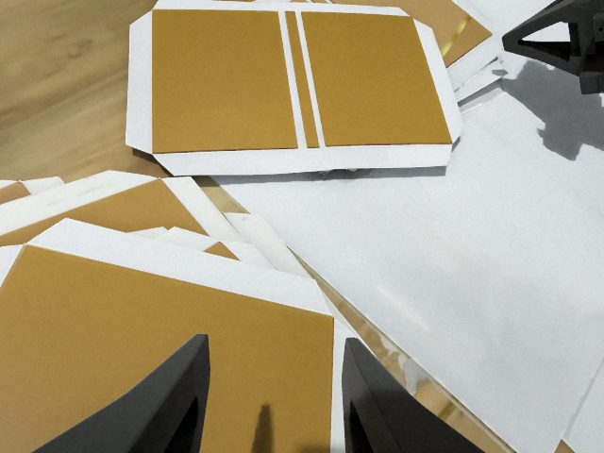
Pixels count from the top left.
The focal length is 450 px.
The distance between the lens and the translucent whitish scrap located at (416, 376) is 33.2 cm.
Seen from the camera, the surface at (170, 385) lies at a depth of 8.0 cm.
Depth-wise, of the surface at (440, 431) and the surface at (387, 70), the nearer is the surface at (440, 431).
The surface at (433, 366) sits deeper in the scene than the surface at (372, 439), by 25.7 cm.
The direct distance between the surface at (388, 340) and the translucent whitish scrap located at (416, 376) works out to 3.2 cm.
